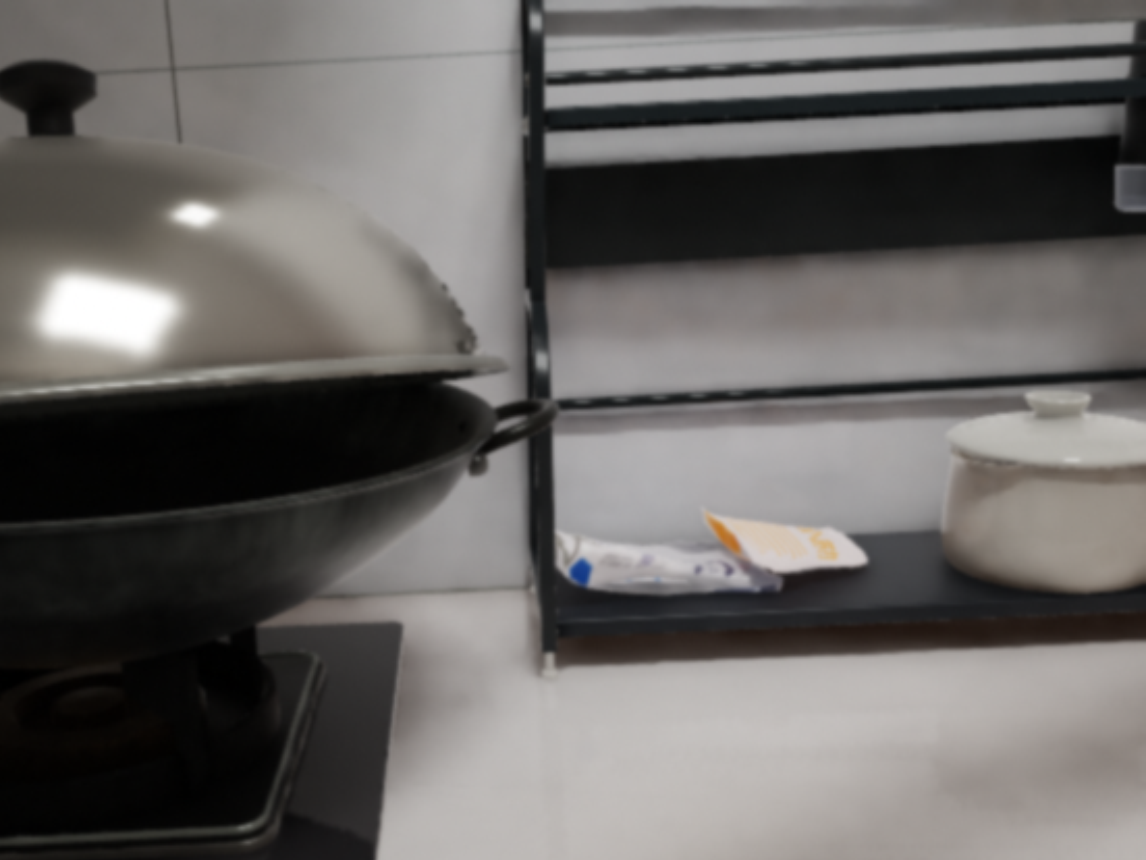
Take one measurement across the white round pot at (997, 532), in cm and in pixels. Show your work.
Real span ≈ 7.8 cm
Opposite edges: (1039, 589), (1051, 467)
Span in pixels = √((1051 - 1039)² + (589 - 467)²) = 123 px
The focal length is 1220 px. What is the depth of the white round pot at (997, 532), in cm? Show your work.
Depth = focal length · real span / span in pixels = 1220 · 7.8 / 123 = 77.4 cm
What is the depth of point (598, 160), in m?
0.859
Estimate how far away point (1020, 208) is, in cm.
84.8
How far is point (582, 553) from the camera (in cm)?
76.5
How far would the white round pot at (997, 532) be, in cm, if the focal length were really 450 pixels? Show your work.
Depth = focal length · real span / span in pixels = 450 · 7.8 / 123 = 28.5 cm
